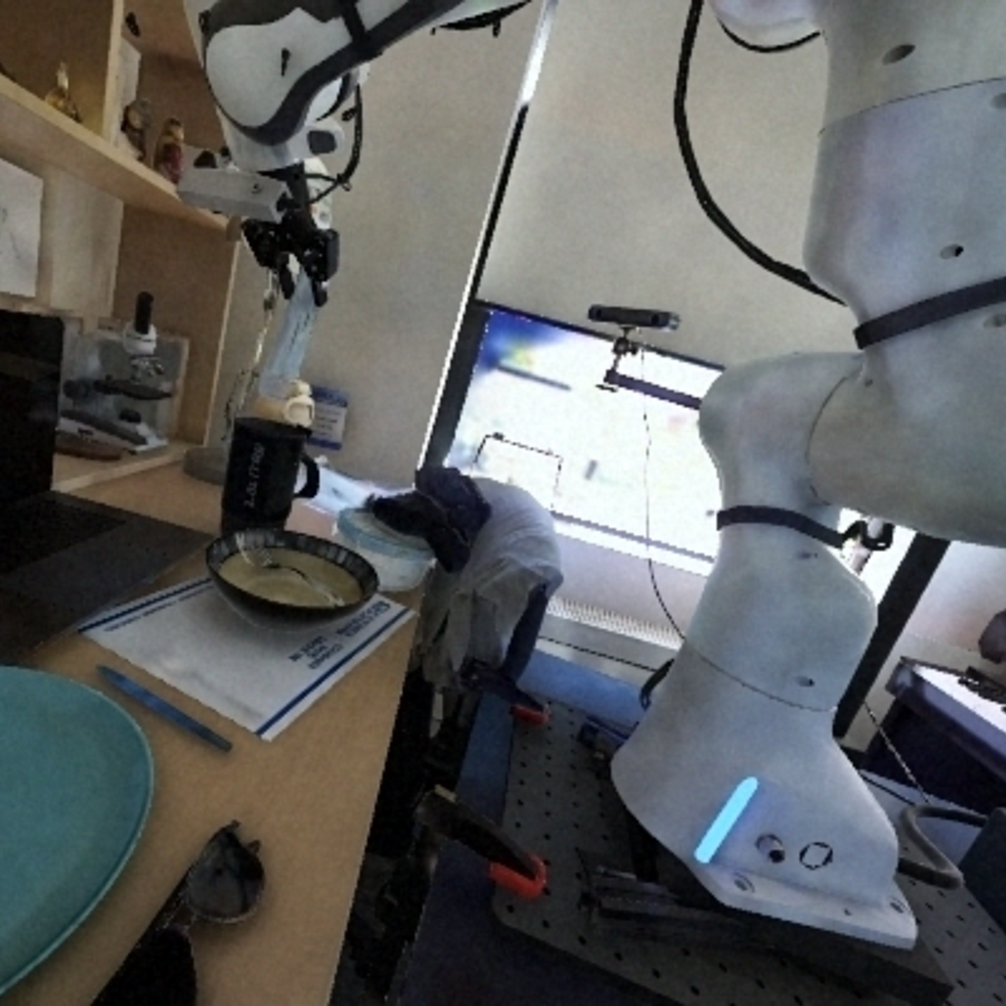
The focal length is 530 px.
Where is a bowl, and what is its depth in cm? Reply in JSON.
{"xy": [340, 564], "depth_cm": 69.8}
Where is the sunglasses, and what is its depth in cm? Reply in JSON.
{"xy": [240, 891], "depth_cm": 30.2}
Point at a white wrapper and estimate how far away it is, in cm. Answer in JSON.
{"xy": [300, 308], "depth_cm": 74.2}
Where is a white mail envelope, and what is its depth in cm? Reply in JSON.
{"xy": [260, 690], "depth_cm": 48.5}
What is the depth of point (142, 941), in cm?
26.4
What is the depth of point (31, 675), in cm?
40.8
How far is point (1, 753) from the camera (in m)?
0.354
